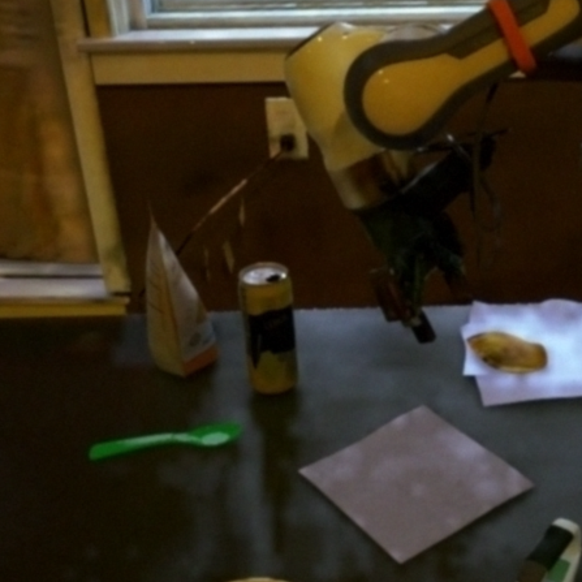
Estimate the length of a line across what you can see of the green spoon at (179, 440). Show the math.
True size ≈ 15.5 cm
Edges: (89, 455), (241, 430)
Size in pixels = sqrt((241 - 89)^2 + (455 - 430)^2) = 154 px
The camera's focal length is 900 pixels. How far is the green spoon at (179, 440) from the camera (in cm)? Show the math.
Distance = focal length * true size / size in pixels = 900 * 15.5 / 154 = 90.6 cm
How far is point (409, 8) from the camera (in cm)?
165.5
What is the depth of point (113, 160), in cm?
169.5
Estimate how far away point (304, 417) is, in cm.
98.0
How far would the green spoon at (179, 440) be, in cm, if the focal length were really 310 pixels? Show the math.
Distance = focal length * true size / size in pixels = 310 * 15.5 / 154 = 31.2 cm
